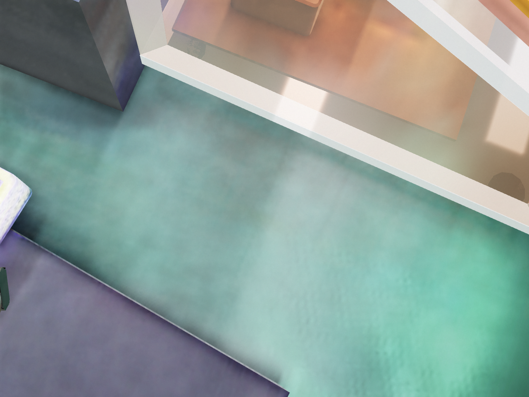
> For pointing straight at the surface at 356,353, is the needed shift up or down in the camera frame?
down
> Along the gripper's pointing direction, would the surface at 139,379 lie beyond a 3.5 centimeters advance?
Yes.
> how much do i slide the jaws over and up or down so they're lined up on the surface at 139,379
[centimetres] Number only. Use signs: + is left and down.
(3.9, 6.5)
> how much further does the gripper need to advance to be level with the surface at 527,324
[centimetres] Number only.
12.0
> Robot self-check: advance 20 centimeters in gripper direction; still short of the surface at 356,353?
No.
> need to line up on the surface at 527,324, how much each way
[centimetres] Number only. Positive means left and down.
(-8.9, 7.0)
